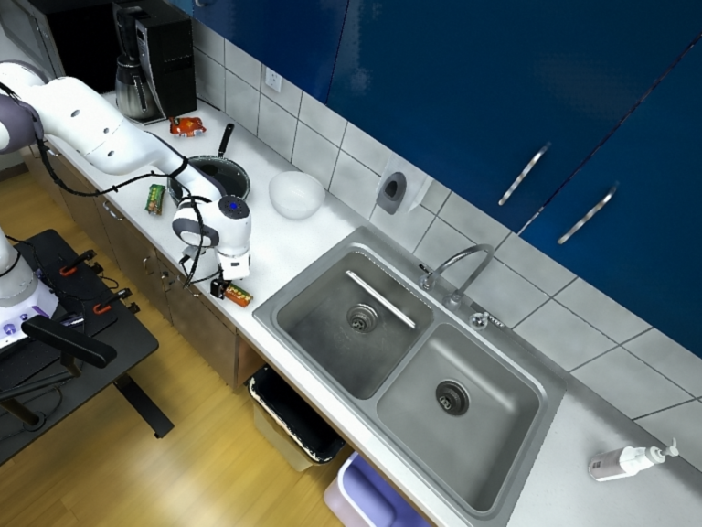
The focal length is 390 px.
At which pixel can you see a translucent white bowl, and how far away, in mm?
[299,200], 1431 mm

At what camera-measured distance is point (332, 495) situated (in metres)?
1.451

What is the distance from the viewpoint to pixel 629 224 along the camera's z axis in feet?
1.958

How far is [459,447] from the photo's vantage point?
1174 mm

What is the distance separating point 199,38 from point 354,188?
34.28 inches

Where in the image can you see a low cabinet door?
(95, 231)

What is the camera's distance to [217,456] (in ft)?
5.289

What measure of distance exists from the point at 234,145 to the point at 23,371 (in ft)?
3.402

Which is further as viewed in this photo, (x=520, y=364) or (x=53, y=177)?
(x=520, y=364)

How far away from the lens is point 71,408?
93.3 cm

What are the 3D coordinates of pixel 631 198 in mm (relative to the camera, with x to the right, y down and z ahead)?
(382, -89, 578)

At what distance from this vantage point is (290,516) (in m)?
1.563

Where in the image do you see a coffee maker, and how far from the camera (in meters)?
[151,40], 1.262 meters

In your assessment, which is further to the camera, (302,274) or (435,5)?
(302,274)

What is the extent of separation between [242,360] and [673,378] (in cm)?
132.3

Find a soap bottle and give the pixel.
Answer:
[622, 465]

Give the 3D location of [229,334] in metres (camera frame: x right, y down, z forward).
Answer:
(-0.423, 0.244, 1.292)

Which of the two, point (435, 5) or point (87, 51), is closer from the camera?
point (435, 5)

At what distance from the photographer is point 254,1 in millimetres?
773

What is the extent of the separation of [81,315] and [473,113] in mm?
1119

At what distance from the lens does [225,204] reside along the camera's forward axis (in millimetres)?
831
